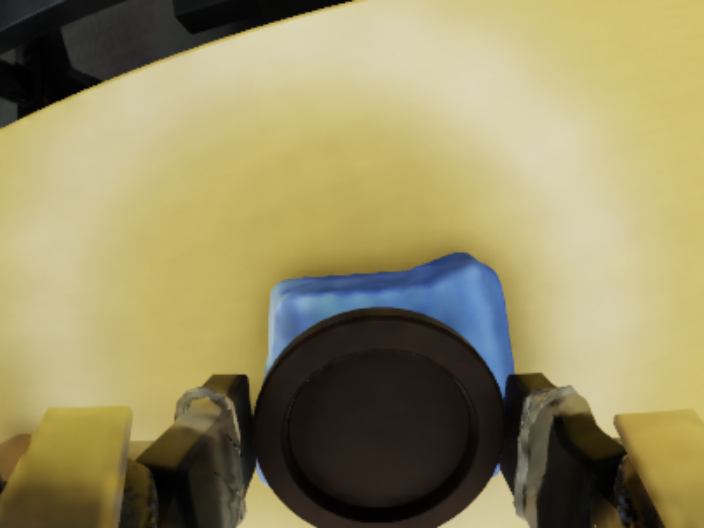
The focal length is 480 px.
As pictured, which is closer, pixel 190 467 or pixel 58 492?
pixel 58 492

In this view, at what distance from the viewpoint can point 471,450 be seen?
0.273 feet

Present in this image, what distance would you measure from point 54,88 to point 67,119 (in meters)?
0.102

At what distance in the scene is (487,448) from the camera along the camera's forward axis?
0.266 ft

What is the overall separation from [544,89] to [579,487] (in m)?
0.102

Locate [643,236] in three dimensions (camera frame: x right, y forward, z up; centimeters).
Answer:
(8.4, 12.0, 0.6)

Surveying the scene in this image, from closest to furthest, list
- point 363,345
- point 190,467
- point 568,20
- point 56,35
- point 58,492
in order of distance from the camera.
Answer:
point 58,492 → point 190,467 → point 363,345 → point 568,20 → point 56,35

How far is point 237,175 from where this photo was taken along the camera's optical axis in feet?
0.396

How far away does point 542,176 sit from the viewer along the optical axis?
11.9 cm

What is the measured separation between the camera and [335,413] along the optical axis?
8.4 centimetres

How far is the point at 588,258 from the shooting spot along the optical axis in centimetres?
12.1

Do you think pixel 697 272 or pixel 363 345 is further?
pixel 697 272

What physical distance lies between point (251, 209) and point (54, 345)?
77 millimetres

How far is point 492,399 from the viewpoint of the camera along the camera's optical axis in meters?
0.079

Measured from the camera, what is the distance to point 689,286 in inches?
4.76

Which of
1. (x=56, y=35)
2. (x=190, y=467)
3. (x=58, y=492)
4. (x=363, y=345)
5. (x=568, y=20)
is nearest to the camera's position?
(x=58, y=492)

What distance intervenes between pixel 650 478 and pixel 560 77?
0.114 m

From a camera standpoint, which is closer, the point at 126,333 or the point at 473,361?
the point at 473,361

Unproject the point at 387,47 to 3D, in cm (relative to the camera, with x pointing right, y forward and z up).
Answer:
(0.9, 11.6, 5.6)

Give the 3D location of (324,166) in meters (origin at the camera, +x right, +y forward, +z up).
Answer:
(-0.007, 0.120, 0.025)

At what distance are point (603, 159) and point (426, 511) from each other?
0.329ft

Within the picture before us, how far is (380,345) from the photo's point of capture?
7.7 cm

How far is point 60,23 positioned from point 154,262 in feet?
0.407
